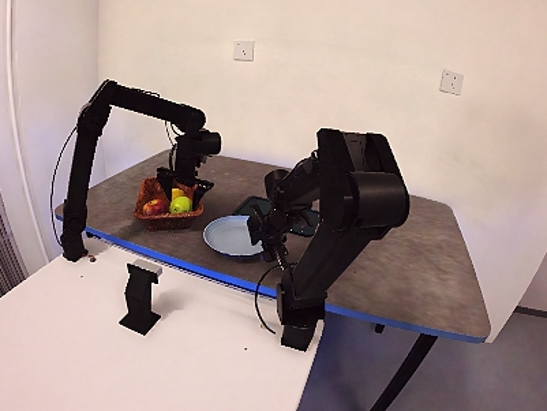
Pixel x=442, y=183 and pixel x=482, y=104 differ in depth, and the closer of them is pixel x=482, y=104.
Pixel x=411, y=225 has a depth from the camera of 102 cm.
The nearer to the camera, of pixel x=255, y=160 and pixel x=520, y=36, is pixel x=520, y=36.
